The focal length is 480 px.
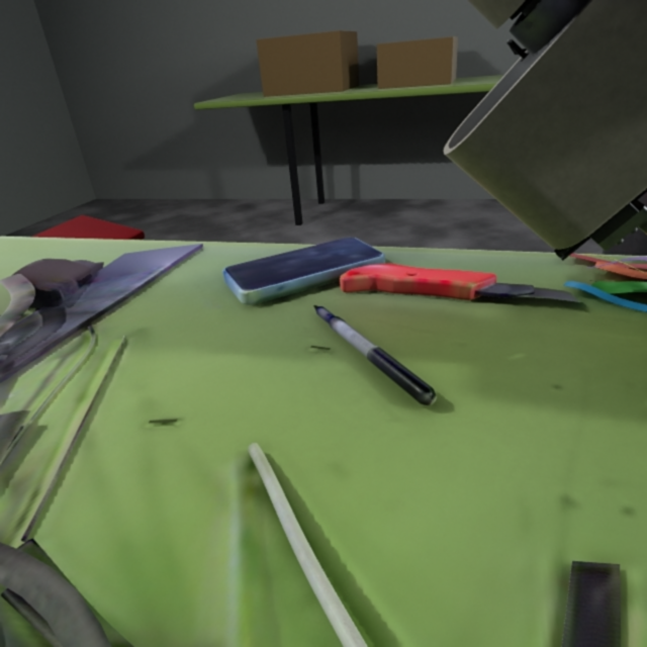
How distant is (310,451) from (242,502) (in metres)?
0.05

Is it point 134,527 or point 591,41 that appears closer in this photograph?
point 591,41

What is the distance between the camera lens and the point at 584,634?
6.79 inches

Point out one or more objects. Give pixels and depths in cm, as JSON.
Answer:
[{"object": "long thin white stick", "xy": [346, 627], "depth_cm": 16.1}, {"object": "red utility knife", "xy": [374, 279], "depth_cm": 43.0}, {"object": "dark strip", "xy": [589, 578], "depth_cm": 19.0}, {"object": "phone", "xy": [262, 283], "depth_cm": 43.7}, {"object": "flat purple-grey strip", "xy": [120, 273], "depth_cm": 51.3}, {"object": "multicoloured woven mat", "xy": [603, 287], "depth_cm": 39.5}]

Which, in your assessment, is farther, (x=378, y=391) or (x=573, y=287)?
(x=573, y=287)

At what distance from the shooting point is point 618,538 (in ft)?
0.68

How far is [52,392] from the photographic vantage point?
333 mm

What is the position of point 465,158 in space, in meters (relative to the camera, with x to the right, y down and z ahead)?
(0.072, -0.084, 0.242)

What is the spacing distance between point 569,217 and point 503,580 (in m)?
0.17

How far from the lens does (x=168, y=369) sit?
1.151ft

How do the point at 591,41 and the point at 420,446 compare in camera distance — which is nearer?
the point at 591,41

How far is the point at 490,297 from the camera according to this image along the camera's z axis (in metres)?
0.41

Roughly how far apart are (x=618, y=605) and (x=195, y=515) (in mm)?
183

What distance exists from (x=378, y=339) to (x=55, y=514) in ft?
0.76

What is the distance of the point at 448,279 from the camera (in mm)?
408

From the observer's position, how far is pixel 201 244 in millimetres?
576

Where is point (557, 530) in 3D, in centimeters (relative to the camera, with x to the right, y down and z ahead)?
(10.4, 9.2, 21.2)

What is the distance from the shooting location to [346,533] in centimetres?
21.9
